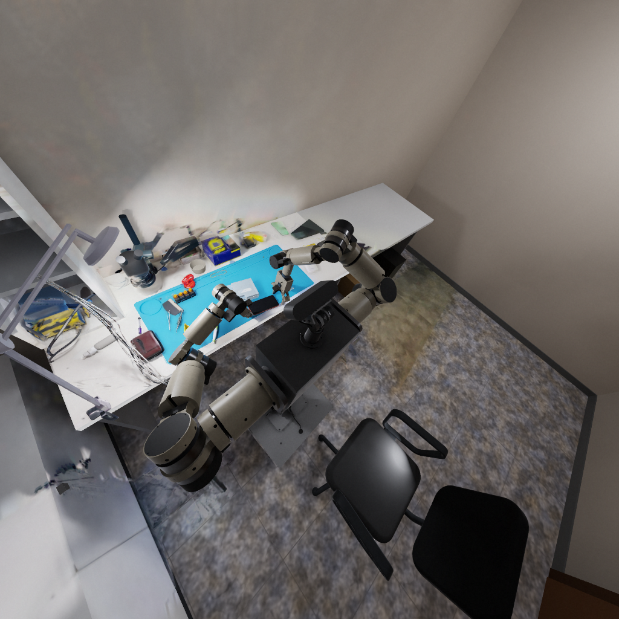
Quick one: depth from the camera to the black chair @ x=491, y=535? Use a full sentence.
The z-distance from the camera to the black chair @ x=491, y=535 is 2.7 ft.

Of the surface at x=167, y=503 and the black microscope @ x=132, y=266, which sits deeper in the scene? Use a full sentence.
Given the surface at x=167, y=503 and the black microscope @ x=132, y=266, the farther one from the lens is the surface at x=167, y=503.

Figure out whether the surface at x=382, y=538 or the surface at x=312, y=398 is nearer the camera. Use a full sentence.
Looking at the surface at x=312, y=398 and the surface at x=382, y=538, what sits nearer the lens is the surface at x=382, y=538.

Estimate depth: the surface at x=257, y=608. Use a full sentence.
The distance between the camera and the surface at x=257, y=608 comes out to 4.0 ft.

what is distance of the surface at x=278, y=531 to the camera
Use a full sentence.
From the viewpoint of this photo, the surface at x=278, y=531 is 4.6 ft away.

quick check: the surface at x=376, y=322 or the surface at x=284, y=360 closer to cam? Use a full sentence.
The nearer to the camera, of the surface at x=376, y=322 and the surface at x=284, y=360, is the surface at x=284, y=360.

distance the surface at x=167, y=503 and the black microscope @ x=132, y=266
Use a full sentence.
The direct distance between the surface at x=167, y=503 and the black microscope @ x=132, y=266 works out to 4.7 ft.

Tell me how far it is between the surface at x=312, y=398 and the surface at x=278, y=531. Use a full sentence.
A straight line from the surface at x=312, y=398 to the surface at x=278, y=531 would be 2.6 ft long.

